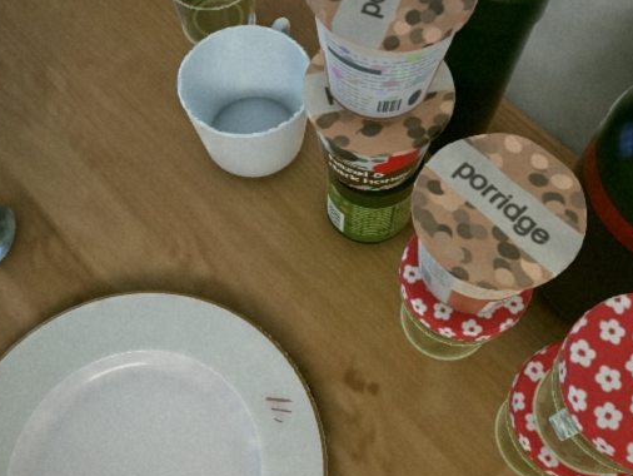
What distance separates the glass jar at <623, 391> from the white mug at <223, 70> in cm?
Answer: 38.0
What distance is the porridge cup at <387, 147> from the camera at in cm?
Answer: 41.7
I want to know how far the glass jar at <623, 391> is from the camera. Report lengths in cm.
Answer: 32.0
